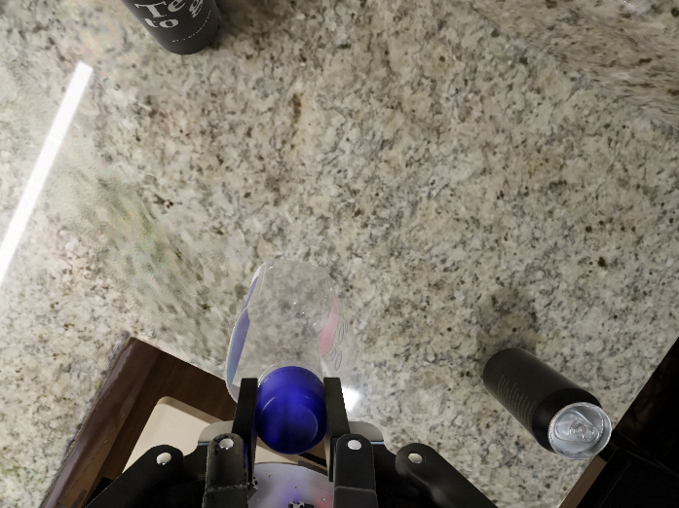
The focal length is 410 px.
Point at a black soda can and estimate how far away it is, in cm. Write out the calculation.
Pixel: (536, 388)
Edge pixels: (522, 427), (570, 379)
Span in the image = sqrt((570 - 522)^2 + (427 - 379)^2) = 68 px
Physical span: about 6.3 cm
Depth = focal length * physical span / span in the image = 410 * 6.3 / 68 = 38.0 cm
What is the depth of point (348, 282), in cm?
46.1
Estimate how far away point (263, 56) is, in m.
0.42
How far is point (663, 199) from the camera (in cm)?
44.9
